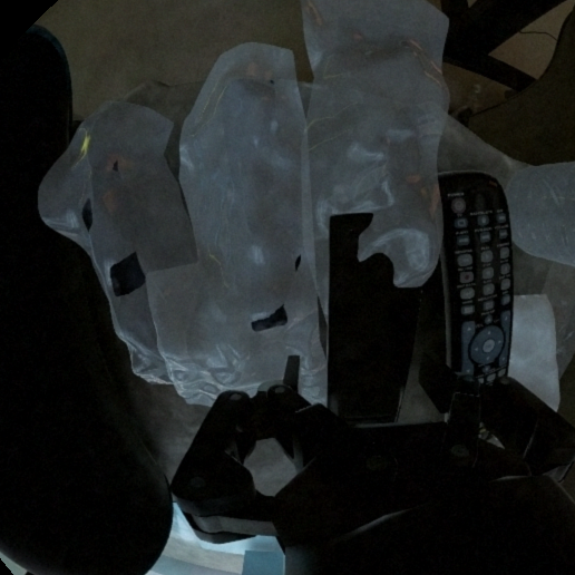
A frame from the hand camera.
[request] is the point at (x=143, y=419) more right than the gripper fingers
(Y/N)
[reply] N
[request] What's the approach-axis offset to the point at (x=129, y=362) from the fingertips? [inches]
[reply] 0.4 in
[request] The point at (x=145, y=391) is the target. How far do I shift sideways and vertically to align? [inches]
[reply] left by 6.4 in and down by 1.4 in
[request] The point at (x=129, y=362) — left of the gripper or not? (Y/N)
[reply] Y
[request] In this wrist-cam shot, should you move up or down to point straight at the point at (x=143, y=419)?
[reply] down
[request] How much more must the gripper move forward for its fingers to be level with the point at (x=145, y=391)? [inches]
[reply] 0.5 in
